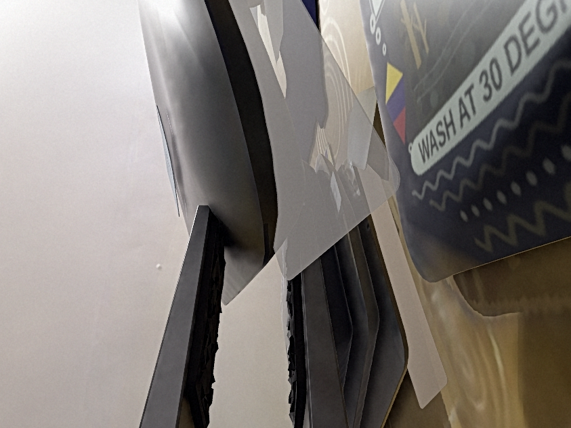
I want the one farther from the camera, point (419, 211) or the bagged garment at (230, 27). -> point (419, 211)
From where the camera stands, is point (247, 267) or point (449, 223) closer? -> point (247, 267)
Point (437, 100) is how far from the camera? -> 17.8 cm
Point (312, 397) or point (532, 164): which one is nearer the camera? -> point (312, 397)
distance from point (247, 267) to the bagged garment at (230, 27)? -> 6.3 cm
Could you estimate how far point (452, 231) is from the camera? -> 18.4 cm
